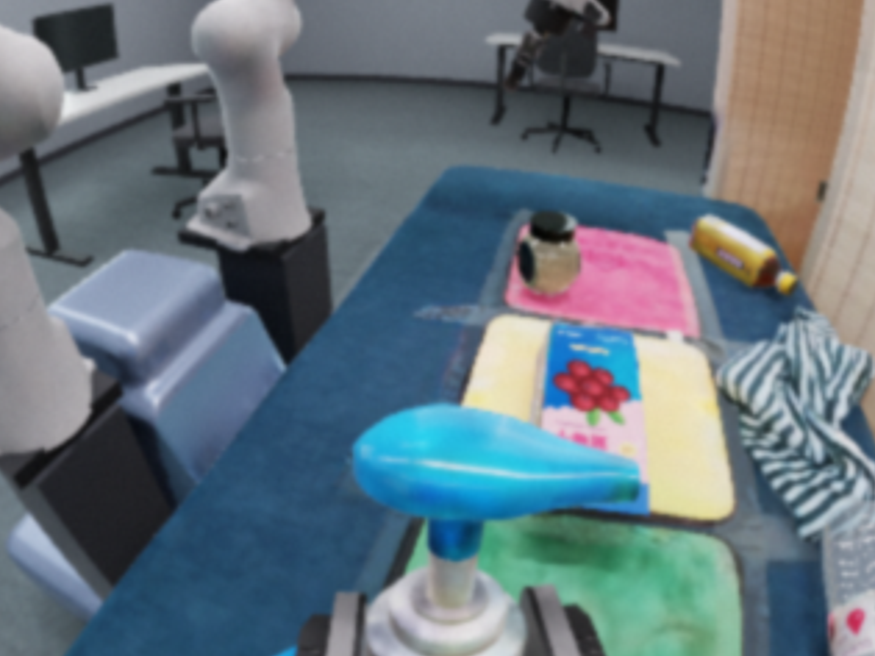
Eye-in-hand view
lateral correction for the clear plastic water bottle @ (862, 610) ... Right.
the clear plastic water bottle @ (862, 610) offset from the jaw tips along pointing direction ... 9 cm.
